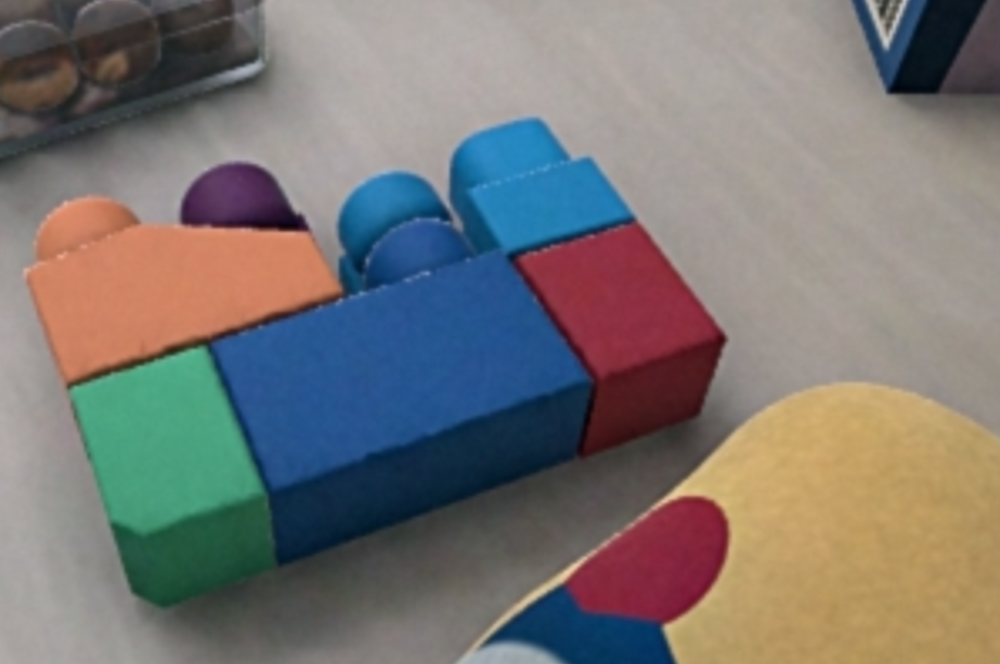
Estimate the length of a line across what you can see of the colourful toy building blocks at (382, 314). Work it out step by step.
True size ≈ 13.2 cm
Opposite edges: (74, 419), (643, 227)
Apparent size = √((643 - 74)² + (419 - 227)²) = 601 px
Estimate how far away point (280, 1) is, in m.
0.39
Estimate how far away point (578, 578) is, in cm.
17.1
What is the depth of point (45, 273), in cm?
27.4
